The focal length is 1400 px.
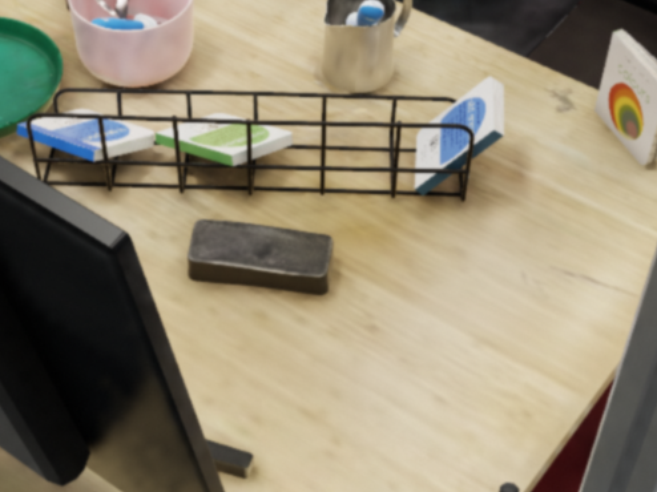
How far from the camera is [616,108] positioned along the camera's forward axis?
4.570ft

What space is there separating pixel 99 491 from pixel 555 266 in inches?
18.24

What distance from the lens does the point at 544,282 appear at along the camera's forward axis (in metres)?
1.273

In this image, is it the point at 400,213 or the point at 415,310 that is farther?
the point at 400,213

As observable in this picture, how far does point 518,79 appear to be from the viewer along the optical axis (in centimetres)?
146.3

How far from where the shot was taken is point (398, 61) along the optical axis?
1.475 metres

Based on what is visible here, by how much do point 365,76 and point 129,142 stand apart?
25.9 cm

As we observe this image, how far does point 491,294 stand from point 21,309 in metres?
0.557

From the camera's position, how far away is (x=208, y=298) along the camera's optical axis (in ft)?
4.087

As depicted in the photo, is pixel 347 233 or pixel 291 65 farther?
pixel 291 65

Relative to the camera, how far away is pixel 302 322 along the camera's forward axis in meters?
1.231

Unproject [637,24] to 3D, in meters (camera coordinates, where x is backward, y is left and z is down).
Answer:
(-2.740, -0.598, -0.428)

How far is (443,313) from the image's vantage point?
124.4 centimetres

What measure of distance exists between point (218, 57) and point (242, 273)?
0.320 meters

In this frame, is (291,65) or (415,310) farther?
(291,65)

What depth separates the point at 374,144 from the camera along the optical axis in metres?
1.389

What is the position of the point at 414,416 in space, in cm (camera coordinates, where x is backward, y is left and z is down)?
(-116.7, -7.1, 14.2)
